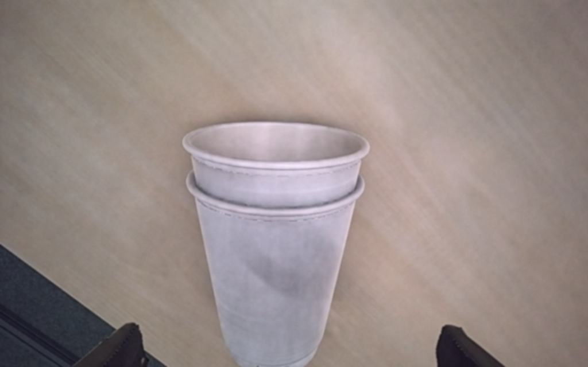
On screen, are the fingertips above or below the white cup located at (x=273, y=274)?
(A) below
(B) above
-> A
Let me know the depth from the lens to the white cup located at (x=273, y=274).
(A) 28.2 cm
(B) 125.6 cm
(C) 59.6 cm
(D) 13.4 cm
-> D
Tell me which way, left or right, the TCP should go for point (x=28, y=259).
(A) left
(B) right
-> A
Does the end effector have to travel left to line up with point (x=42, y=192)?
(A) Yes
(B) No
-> A
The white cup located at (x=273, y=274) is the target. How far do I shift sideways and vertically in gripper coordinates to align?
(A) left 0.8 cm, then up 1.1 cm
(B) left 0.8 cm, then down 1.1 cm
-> B
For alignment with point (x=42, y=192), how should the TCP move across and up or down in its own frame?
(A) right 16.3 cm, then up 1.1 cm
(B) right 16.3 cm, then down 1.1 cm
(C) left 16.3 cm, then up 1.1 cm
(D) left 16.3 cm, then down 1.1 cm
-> D
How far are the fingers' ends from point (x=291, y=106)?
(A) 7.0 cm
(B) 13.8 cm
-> B
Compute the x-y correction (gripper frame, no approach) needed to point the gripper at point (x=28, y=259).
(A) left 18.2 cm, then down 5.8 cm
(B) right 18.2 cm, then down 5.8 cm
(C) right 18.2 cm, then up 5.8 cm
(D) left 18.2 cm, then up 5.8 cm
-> A
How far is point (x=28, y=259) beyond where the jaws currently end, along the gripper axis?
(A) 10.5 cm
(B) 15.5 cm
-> A
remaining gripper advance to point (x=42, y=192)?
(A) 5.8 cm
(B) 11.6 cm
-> B
